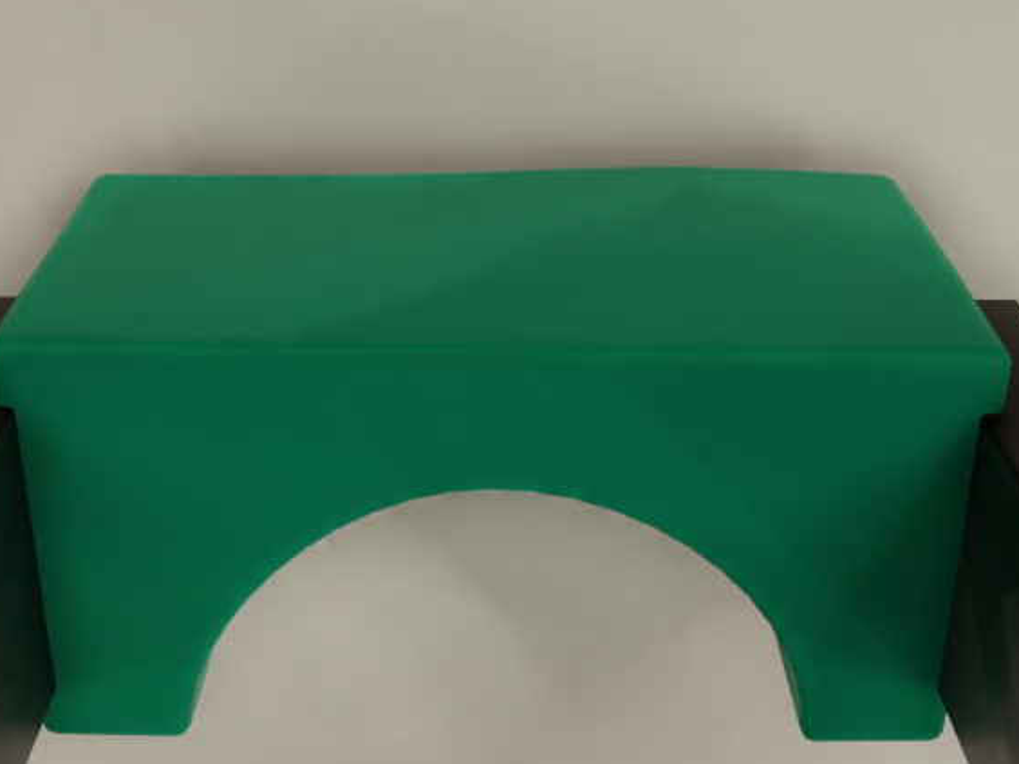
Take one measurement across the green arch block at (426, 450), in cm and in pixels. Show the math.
True span: about 5.7 cm
Endpoints: (19, 448), (975, 455)
Span in pixels = sqrt((975 - 19)^2 + (455 - 448)^2) = 956 px
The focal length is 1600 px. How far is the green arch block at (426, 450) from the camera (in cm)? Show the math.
Depth = focal length * true span / span in pixels = 1600 * 5.7 / 956 = 9.5 cm
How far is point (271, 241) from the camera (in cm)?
10.7
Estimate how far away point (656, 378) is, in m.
0.093
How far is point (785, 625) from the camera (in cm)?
10.1
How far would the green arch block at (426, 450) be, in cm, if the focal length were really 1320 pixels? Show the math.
Depth = focal length * true span / span in pixels = 1320 * 5.7 / 956 = 7.9 cm
